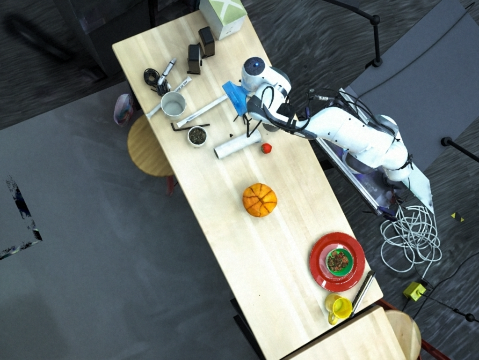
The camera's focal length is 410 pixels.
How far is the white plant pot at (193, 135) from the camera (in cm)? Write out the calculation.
Real size: about 8.6 cm
Edges: (197, 126), (197, 147)
Apparent size = 147 - 126 = 21 px
Depth = focal length * real size / apparent size = 410 * 8.6 / 21 = 167.9 cm
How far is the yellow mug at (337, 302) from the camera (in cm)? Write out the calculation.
Real size: about 10.8 cm
Edges: (335, 293), (341, 318)
Apparent size = sqrt((341 - 335)^2 + (318 - 293)^2) = 26 px
Depth = focal length * real size / apparent size = 410 * 10.8 / 26 = 170.3 cm
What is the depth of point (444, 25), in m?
2.163
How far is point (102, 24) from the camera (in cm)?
196.1
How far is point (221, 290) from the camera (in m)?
2.658
